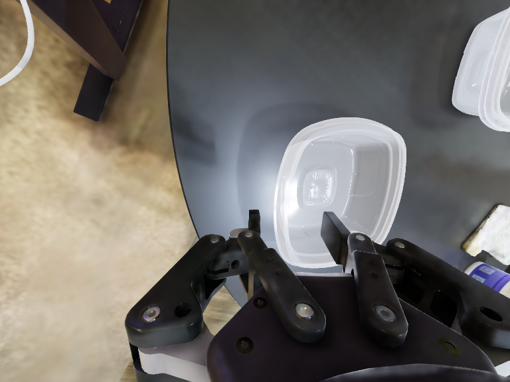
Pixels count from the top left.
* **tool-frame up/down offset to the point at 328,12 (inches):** 7.4 up
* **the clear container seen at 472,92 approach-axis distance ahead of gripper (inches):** 7.2
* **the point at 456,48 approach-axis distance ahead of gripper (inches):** 8.3
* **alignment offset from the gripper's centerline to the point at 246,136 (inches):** 1.4 to the left; 2.3 up
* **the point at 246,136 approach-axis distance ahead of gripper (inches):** 3.8
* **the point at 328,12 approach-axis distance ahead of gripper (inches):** 5.2
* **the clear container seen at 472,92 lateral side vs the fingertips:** right
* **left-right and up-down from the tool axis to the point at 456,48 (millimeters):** 274 to the right; 177 up
